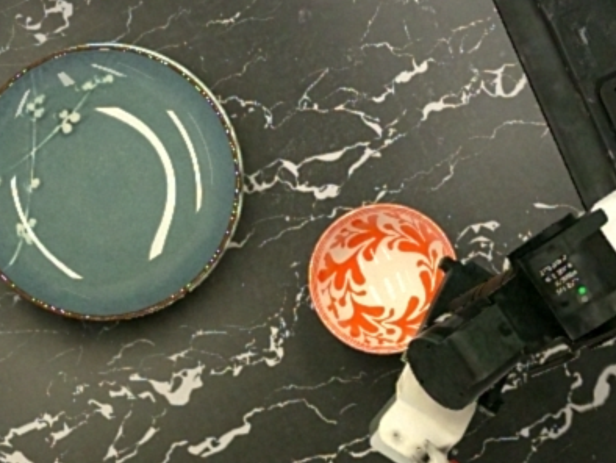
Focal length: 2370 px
The image puts the dark teal plate at pixel 74,224 at a depth of 1.84 m.
In this image, the depth of point 68,451 is roughly 1.86 m.
The distance from point 540,83 to the dark teal plate at pixel 74,224 is 0.39 m.
